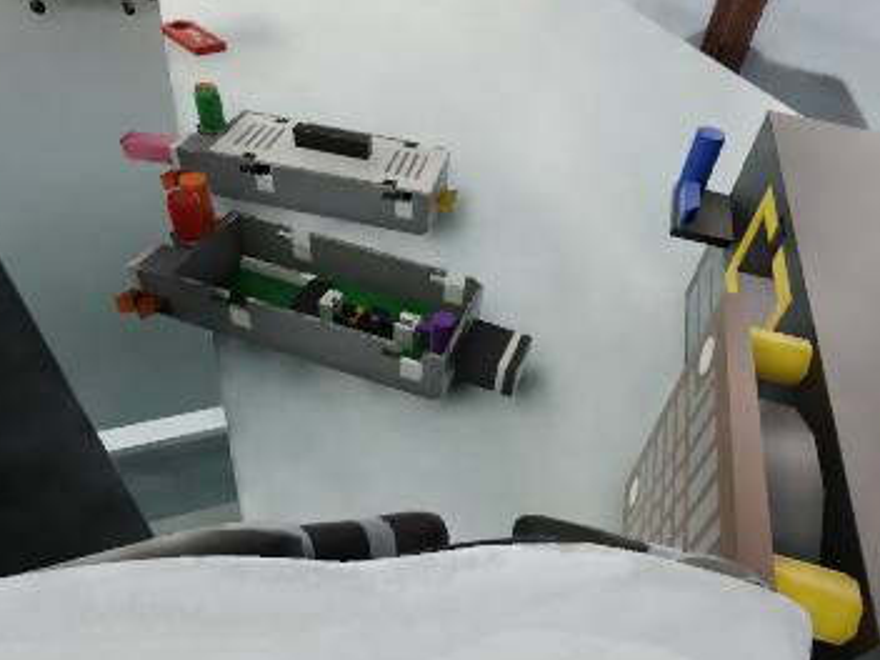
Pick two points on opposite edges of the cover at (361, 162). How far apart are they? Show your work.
Physical size ≈ 15.1 cm
Edges: (221, 137), (437, 176)
Size in the image = √((437 - 221)² + (176 - 137)²) = 219 px
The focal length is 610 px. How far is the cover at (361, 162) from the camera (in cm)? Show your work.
Distance = focal length · physical size / size in the image = 610 · 15.1 / 219 = 42.1 cm
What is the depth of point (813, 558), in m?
0.157
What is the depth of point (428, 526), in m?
0.125
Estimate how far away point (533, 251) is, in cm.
42.4
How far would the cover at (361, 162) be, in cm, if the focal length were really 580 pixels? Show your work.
Distance = focal length · physical size / size in the image = 580 · 15.1 / 219 = 40.0 cm
